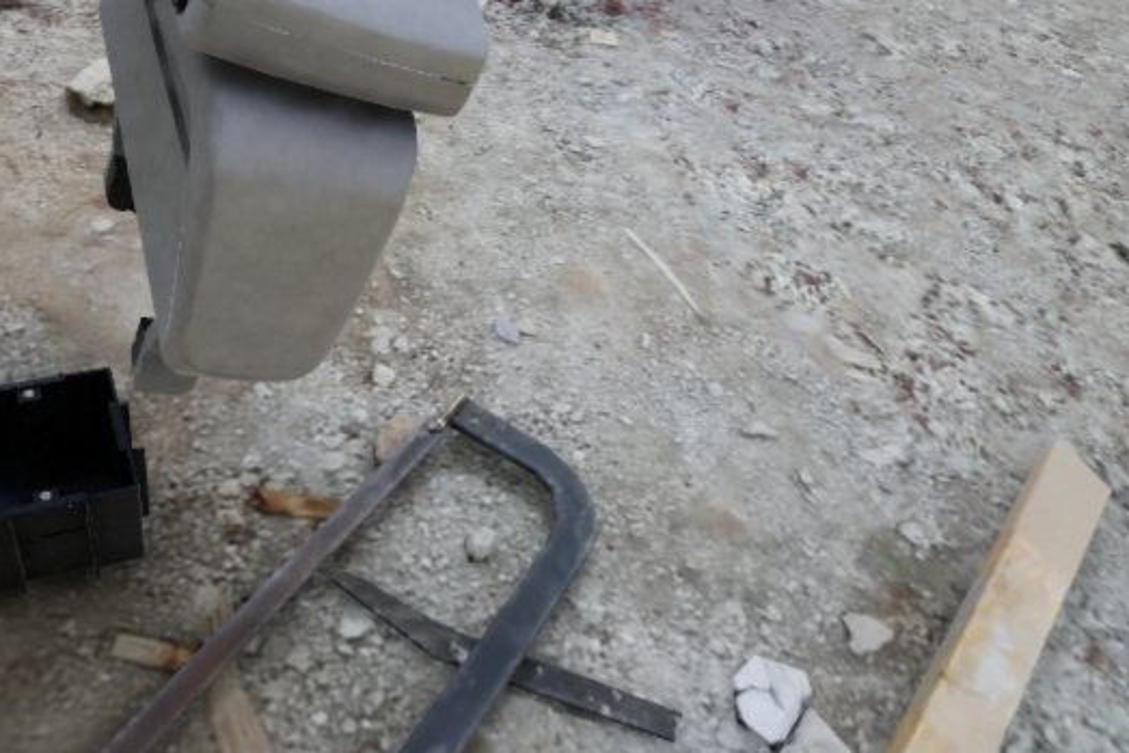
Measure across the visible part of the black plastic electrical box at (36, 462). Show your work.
Actual span ≈ 7.6 cm
Endpoints: (23, 382), (56, 573)
Span in the image = √((56 − 23)² + (573 − 382)²) = 194 px
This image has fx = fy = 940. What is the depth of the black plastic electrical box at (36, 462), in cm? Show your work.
Depth = focal length × actual span / span in the image = 940 × 7.6 / 194 = 36.8 cm
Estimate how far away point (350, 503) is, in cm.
39.7
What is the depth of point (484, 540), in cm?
40.4
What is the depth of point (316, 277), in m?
0.215
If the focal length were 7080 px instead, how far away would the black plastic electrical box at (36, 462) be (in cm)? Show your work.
Depth = focal length × actual span / span in the image = 7080 × 7.6 / 194 = 277.4 cm
